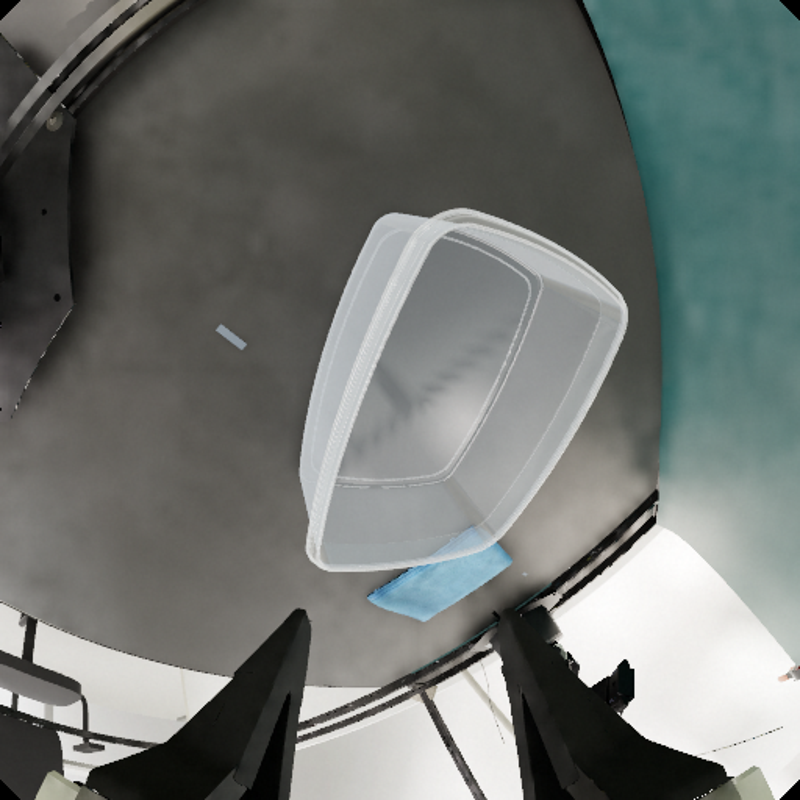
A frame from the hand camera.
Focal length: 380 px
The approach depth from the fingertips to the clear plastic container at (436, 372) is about 17.0 cm.
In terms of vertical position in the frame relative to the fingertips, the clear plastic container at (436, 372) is further up.
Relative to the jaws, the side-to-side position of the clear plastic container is 2.3 cm right.
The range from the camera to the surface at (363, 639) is 45.8 cm.
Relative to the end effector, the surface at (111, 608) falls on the left.
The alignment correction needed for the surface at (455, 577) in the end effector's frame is 6.6 cm right and 23.5 cm down.
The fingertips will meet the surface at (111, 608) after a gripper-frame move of 28.0 cm left, 17.0 cm down and 10.3 cm forward.
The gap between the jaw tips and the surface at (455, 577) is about 35.5 cm.
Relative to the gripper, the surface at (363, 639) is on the left.
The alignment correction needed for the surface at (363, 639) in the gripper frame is 5.3 cm left and 36.3 cm down.
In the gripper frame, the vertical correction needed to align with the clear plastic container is 4.0 cm up.
